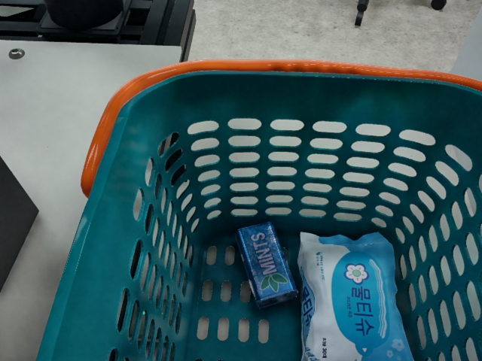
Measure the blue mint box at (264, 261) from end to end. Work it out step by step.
Real span ≈ 7.7 cm
Endpoints: (253, 225), (278, 302)
Apparent span = sqrt((278 - 253)^2 + (302 - 225)^2) = 81 px
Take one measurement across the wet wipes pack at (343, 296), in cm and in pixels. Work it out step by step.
Real span ≈ 7.7 cm
Endpoints: (302, 298), (395, 295)
Apparent span = sqrt((395 - 302)^2 + (298 - 295)^2) = 93 px
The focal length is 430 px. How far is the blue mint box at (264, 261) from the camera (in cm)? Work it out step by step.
Distance from the camera = focal length * real span / apparent span = 430 * 7.7 / 81 = 40.9 cm
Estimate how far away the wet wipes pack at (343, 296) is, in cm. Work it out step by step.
Distance from the camera = focal length * real span / apparent span = 430 * 7.7 / 93 = 35.6 cm
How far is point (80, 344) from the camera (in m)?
0.20
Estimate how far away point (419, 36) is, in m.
1.72
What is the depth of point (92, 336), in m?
0.22
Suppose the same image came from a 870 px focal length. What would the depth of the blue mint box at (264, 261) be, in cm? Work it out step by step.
Distance from the camera = focal length * real span / apparent span = 870 * 7.7 / 81 = 82.7 cm
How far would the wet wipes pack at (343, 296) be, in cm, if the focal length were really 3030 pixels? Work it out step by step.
Distance from the camera = focal length * real span / apparent span = 3030 * 7.7 / 93 = 250.9 cm
